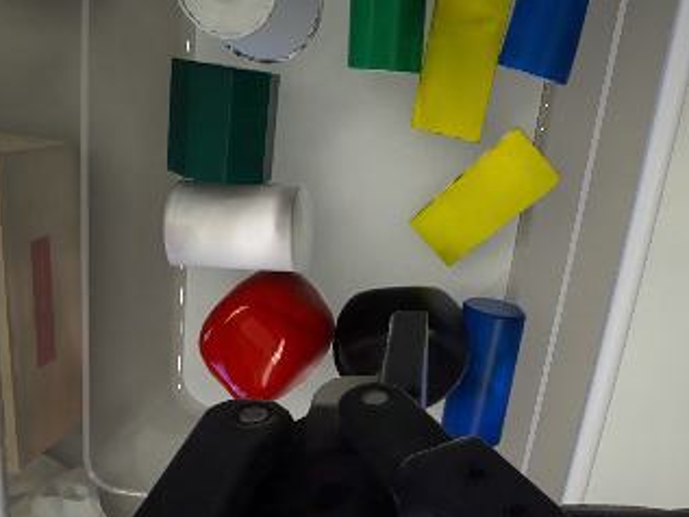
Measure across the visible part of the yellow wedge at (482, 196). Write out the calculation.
True span ≈ 2.7 cm
Edges: (462, 173), (506, 223)
Span in the image = sqrt((506 - 462)^2 + (223 - 173)^2) = 67 px
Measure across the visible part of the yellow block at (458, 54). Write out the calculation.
True span ≈ 2.9 cm
Edges: (426, 48), (497, 63)
Span in the image = sqrt((497 - 426)^2 + (63 - 48)^2) = 73 px
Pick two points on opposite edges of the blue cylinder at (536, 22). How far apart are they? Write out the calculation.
True span ≈ 2.7 cm
Edges: (511, 15), (580, 35)
Span in the image = sqrt((580 - 511)^2 + (35 - 15)^2) = 72 px
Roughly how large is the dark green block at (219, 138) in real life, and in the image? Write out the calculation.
True span ≈ 4.4 cm
Edges: (216, 182), (226, 65)
Span in the image = sqrt((226 - 216)^2 + (182 - 65)^2) = 117 px
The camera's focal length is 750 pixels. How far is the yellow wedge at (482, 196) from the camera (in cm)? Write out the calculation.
Depth = focal length * true span / span in the image = 750 * 2.7 / 67 = 30.2 cm
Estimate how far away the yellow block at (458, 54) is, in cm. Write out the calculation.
Depth = focal length * true span / span in the image = 750 * 2.9 / 73 = 29.8 cm
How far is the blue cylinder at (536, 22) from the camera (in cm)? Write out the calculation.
Depth = focal length * true span / span in the image = 750 * 2.7 / 72 = 28.1 cm
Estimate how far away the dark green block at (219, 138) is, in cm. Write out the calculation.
Depth = focal length * true span / span in the image = 750 * 4.4 / 117 = 28.2 cm
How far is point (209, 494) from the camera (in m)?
0.10
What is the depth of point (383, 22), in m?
0.28
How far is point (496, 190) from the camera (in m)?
0.31
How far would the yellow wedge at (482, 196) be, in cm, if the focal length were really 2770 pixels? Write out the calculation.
Depth = focal length * true span / span in the image = 2770 * 2.7 / 67 = 111.6 cm
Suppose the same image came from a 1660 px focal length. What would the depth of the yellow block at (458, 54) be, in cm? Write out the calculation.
Depth = focal length * true span / span in the image = 1660 * 2.9 / 73 = 65.9 cm
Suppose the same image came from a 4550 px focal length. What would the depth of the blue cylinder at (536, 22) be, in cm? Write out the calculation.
Depth = focal length * true span / span in the image = 4550 * 2.7 / 72 = 170.6 cm
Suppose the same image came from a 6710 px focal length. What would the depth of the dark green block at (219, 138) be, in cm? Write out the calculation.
Depth = focal length * true span / span in the image = 6710 * 4.4 / 117 = 252.3 cm
